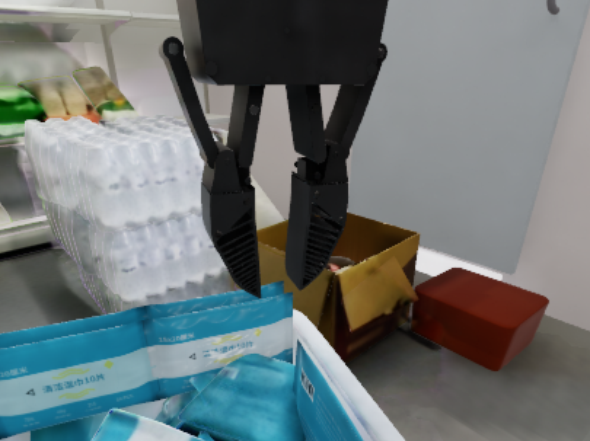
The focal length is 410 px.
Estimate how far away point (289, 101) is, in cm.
21.0
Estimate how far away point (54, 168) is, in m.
1.19
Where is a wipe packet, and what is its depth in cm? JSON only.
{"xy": [21, 400], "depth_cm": 32.4}
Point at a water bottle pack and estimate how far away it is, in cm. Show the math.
Location: (140, 160)
Opposite edges: (130, 135), (141, 224)
Size in the image = √((141 − 130)² + (224 − 135)²) = 90 px
Physical size ≈ 23.9 cm
Distance from the camera = focal length × physical size / size in the image = 410 × 23.9 / 90 = 108.9 cm
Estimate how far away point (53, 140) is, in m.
1.17
